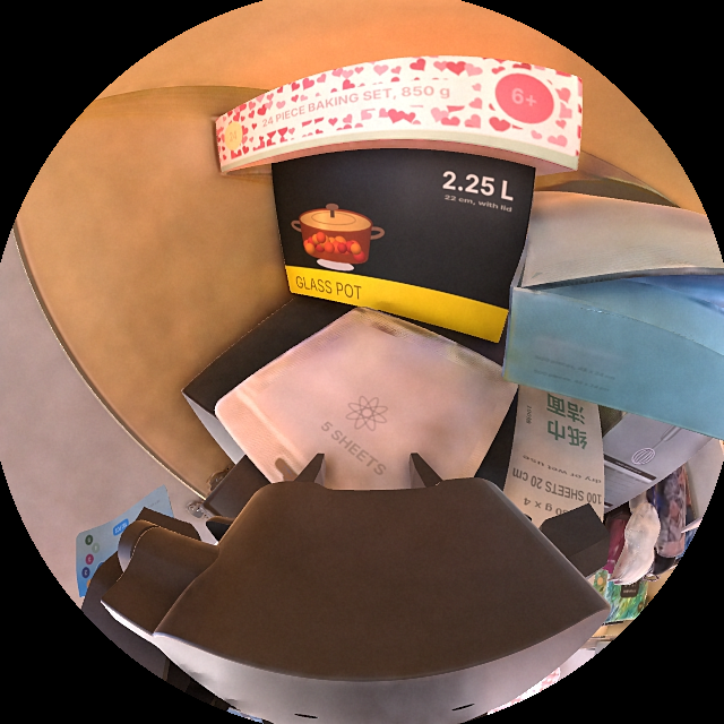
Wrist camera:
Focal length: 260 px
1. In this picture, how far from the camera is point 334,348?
about 21.1 cm
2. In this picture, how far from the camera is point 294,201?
about 24.7 cm
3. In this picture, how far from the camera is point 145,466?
about 20.2 cm
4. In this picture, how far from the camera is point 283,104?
about 11.2 cm
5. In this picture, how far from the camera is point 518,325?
about 10.4 cm
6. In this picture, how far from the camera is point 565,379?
about 10.4 cm
